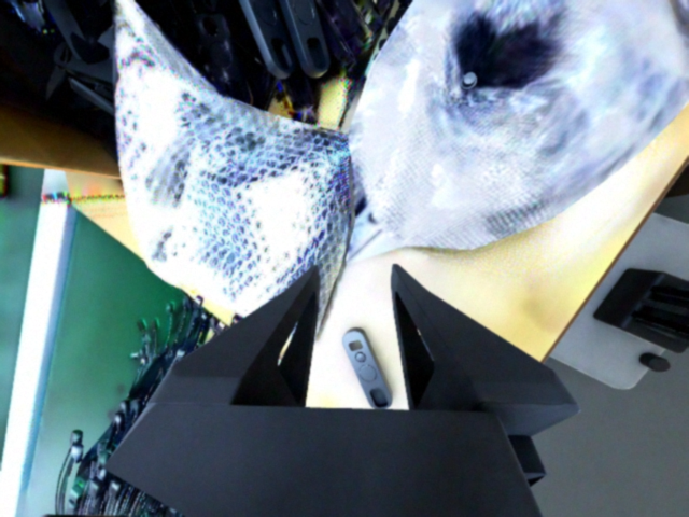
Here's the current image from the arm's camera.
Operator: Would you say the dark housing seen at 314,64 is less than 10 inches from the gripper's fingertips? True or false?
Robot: true
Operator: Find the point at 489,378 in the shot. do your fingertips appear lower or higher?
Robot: higher
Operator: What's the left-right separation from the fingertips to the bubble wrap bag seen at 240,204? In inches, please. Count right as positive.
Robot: -4.0
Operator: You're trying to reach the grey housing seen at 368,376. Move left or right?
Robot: right
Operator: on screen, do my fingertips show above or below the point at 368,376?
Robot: above
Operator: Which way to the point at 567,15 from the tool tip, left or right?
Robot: right
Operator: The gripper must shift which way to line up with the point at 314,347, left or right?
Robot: left
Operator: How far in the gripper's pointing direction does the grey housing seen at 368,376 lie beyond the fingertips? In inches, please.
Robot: 0.5
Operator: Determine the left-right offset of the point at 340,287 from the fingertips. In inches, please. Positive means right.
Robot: -0.5
